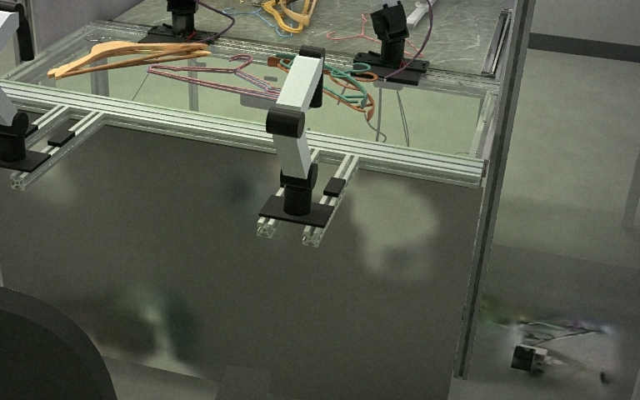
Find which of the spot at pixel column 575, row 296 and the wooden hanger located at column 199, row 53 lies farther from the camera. The spot at pixel column 575, row 296.
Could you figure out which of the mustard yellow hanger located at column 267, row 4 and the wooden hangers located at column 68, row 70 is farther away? The mustard yellow hanger.
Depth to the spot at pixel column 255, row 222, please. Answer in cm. Approximately 215 centimeters.
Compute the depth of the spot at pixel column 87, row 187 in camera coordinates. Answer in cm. Approximately 223 centimeters.
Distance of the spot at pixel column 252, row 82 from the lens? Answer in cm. Approximately 227 centimeters.
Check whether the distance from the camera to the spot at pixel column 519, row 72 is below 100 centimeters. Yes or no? No.
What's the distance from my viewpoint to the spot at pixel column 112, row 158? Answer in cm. Approximately 217 centimeters.
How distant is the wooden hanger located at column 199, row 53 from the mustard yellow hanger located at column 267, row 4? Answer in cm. Approximately 48 centimeters.
